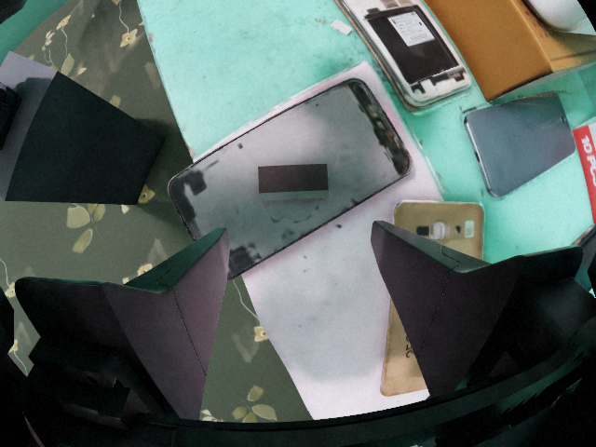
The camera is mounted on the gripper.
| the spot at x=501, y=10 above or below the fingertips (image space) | above |
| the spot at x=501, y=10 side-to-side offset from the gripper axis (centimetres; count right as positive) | 14.8 |
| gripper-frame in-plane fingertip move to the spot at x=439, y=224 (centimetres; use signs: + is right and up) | 10.7, -2.9 |
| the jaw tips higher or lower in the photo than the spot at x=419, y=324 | higher |
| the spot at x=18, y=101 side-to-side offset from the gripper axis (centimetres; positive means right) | -27.8 |
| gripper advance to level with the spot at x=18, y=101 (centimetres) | 12.1 |
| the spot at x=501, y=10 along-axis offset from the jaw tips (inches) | 2.5 |
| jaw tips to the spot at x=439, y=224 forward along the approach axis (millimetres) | 60 |
